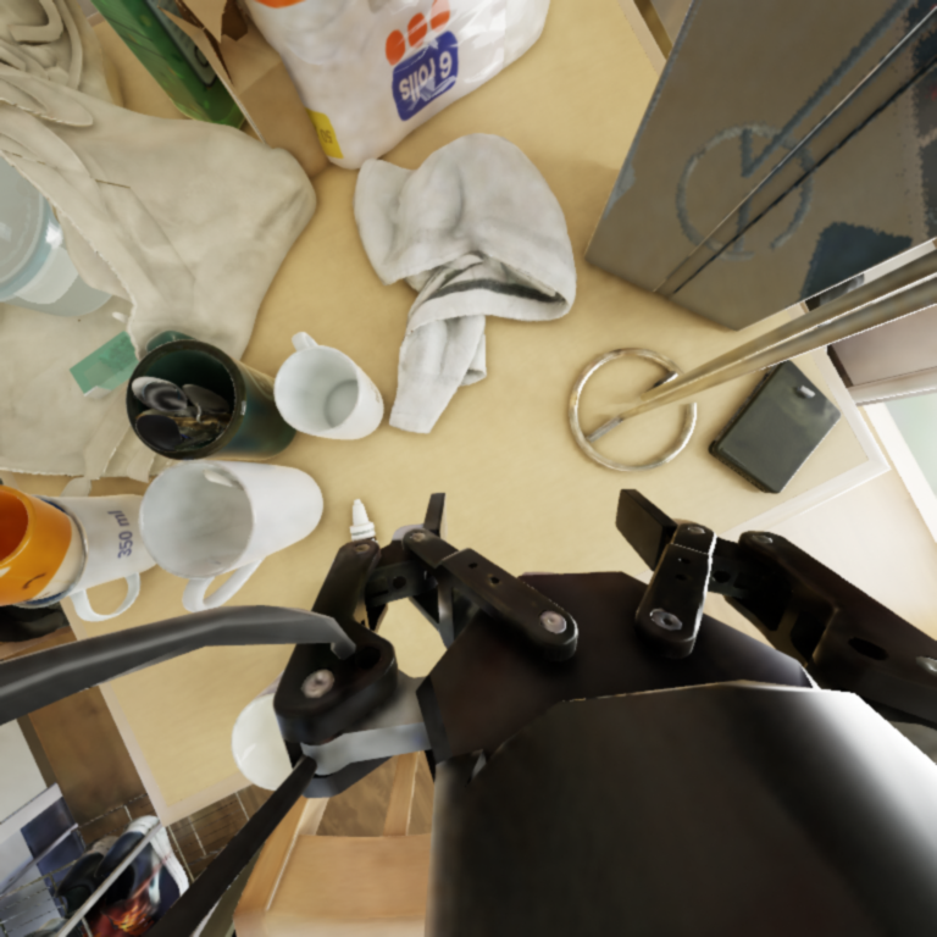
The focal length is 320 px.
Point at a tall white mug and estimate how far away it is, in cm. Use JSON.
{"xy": [212, 519], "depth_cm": 29.9}
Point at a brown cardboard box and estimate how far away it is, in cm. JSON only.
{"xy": [234, 67], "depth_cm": 27.1}
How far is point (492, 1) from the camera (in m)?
0.302
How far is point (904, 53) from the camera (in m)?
0.145
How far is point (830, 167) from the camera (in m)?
0.189
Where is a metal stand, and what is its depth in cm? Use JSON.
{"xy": [811, 320], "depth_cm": 16.4}
